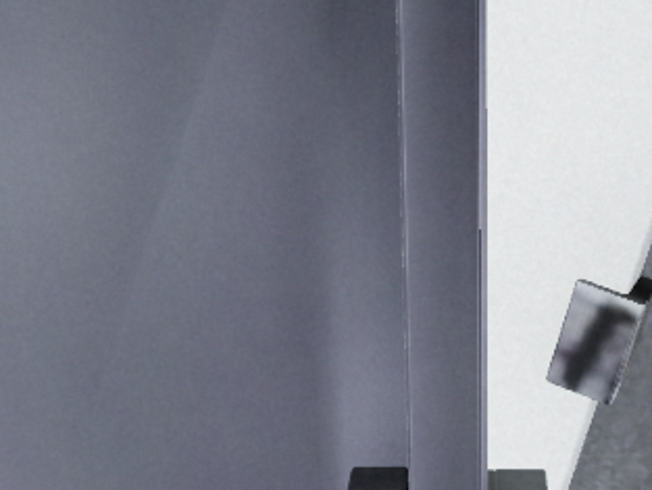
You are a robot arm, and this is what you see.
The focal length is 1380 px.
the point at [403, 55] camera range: 0.111m
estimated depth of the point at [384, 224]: 0.143m
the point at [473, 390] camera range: 0.116m
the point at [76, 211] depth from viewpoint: 0.159m
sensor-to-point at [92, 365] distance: 0.164m
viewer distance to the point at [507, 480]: 0.136m
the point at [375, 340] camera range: 0.148m
